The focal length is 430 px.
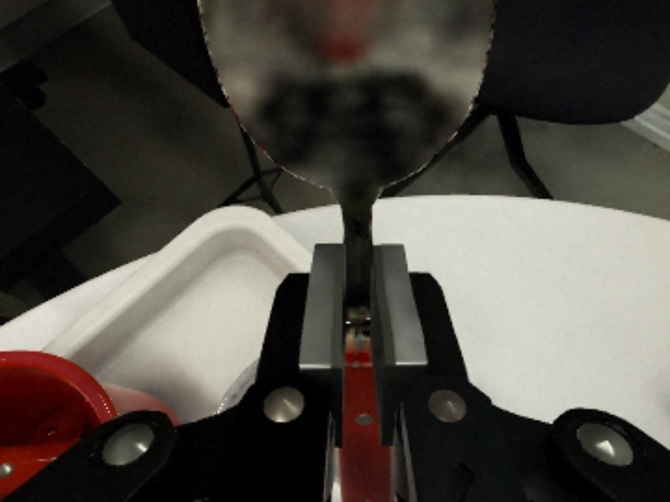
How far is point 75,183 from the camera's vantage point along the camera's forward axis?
884 mm

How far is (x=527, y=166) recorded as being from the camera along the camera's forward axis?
985 mm

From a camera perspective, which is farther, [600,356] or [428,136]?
[600,356]

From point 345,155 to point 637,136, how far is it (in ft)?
4.622

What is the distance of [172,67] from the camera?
1280 mm

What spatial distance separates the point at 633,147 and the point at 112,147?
56.60 inches

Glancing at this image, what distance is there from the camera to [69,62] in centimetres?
131.7

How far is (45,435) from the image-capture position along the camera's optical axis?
19.4 centimetres

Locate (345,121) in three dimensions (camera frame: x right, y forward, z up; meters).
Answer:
(0.002, 0.078, 0.024)

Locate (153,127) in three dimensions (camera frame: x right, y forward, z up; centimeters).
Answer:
(-50.8, 121.2, 34.8)

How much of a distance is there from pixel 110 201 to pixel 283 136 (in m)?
0.984

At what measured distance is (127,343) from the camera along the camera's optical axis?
22.9 cm

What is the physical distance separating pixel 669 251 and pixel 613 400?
101 mm

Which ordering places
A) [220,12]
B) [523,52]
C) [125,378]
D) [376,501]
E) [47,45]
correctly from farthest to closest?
1. [47,45]
2. [523,52]
3. [125,378]
4. [376,501]
5. [220,12]

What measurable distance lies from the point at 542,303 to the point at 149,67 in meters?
1.389

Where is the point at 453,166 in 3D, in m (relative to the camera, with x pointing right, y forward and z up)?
(0.321, 1.139, 0.229)

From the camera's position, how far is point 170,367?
225 mm

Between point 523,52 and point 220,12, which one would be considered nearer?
point 220,12

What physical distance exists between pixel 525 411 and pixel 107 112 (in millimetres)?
1353

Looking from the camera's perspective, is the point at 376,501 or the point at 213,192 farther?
the point at 213,192

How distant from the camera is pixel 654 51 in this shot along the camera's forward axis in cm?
63.9

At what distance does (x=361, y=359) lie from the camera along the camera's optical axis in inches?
4.13

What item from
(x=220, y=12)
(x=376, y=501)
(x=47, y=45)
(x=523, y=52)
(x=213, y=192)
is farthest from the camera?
(x=47, y=45)
